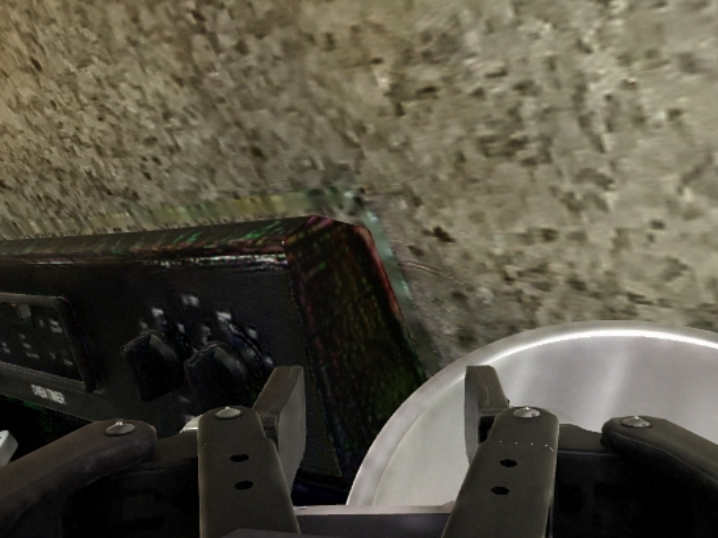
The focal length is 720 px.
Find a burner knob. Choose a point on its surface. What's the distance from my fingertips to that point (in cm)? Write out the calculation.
Where the fingertips would meet: at (384, 403), depth ≈ 18.3 cm
Burner knob: at (218, 381), depth ≈ 42.3 cm
Forward = object depth - fingertip depth = 42.3 - 18.3 = 24.0 cm
Right of the fingertips ≈ -10.1 cm
Down from the fingertips ≈ 2.7 cm
Total distance = sqrt(forward^2 + right^2 + down^2) = sqrt(24.0^2 + (-10.1)^2 + 2.7^2) = 26.2 cm
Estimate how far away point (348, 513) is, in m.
0.107
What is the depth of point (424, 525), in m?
0.102
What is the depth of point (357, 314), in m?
0.422
